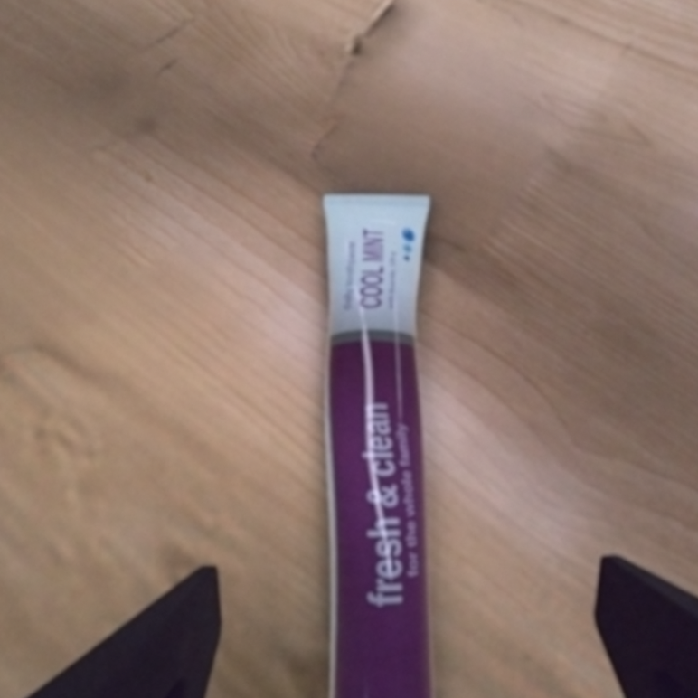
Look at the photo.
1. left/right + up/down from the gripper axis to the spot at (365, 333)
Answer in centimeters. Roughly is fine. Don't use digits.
one centimetre to the left, three centimetres up
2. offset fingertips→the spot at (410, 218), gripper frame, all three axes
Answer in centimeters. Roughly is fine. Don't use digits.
one centimetre to the right, seven centimetres up, twelve centimetres forward
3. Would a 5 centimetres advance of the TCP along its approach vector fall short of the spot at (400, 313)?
yes
